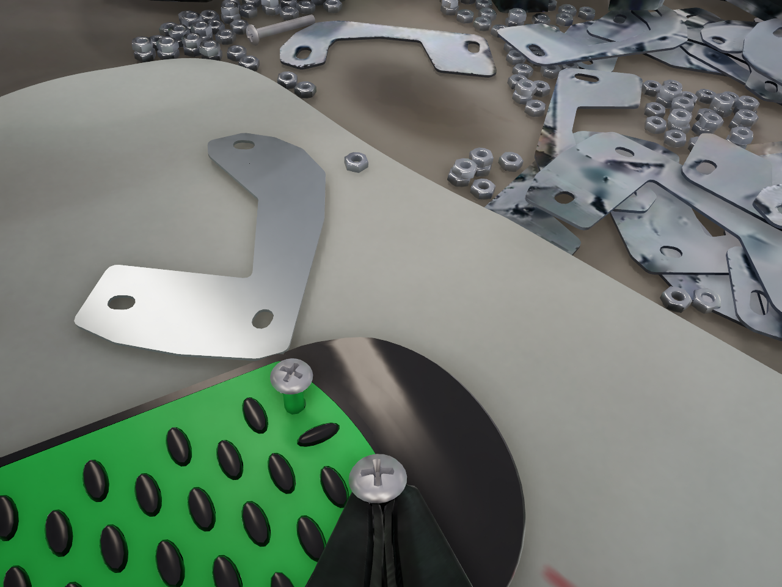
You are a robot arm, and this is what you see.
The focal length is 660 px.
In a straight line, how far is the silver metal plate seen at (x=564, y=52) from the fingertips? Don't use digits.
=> two hundred eighteen millimetres
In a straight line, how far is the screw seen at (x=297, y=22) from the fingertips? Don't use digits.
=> two hundred twenty-seven millimetres
